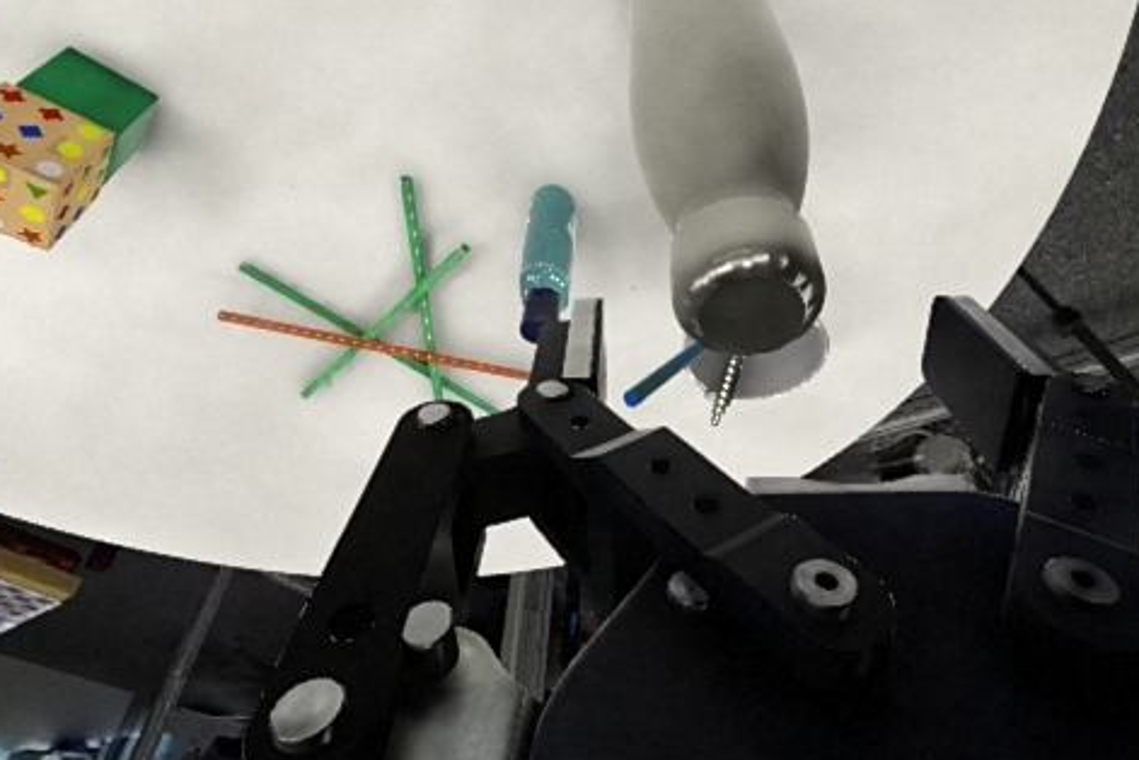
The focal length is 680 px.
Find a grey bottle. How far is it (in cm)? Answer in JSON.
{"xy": [709, 139], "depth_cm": 21.8}
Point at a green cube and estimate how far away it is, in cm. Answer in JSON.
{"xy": [85, 83], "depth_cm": 39.0}
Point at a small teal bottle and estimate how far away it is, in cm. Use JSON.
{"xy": [554, 265], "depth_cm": 40.6}
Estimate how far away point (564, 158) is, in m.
0.450
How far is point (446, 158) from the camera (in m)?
0.450
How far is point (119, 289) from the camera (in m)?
0.533
